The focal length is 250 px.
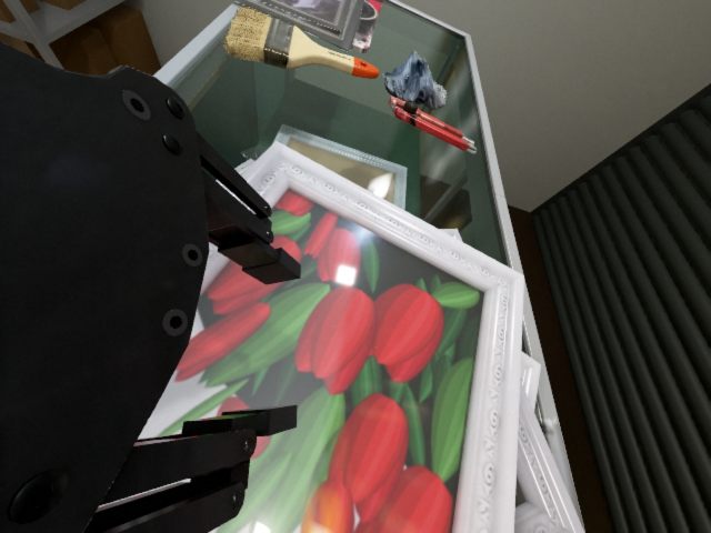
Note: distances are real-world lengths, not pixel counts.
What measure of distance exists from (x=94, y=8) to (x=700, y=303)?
10.022 ft

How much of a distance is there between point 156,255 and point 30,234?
1.6 centimetres

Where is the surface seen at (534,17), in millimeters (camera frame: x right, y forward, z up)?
(874, 1207, 1215)

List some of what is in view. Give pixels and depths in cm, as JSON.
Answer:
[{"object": "wide cream brush", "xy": [266, 31], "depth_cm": 37.0}, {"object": "red utility knife", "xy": [407, 116], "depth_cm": 39.2}, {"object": "blue denim rag", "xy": [414, 83], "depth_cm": 40.4}]

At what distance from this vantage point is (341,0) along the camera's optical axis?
1.716 ft

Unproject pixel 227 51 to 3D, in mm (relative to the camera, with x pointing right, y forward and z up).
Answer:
(-178, 345, 299)

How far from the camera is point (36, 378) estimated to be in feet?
0.098

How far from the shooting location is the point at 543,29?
1.239 metres

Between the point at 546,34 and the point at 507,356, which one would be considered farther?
the point at 546,34

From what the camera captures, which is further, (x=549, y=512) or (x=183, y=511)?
(x=549, y=512)

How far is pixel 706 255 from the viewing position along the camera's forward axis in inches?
45.88

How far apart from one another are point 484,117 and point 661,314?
1610 mm

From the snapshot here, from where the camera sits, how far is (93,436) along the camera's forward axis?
3.4 cm

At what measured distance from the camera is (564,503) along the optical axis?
0.174 metres

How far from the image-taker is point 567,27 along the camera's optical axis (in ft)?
4.007

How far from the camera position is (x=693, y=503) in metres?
1.024

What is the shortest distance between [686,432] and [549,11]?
79.46 inches

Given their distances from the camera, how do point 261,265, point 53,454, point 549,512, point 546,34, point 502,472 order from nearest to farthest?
point 53,454 → point 261,265 → point 502,472 → point 549,512 → point 546,34
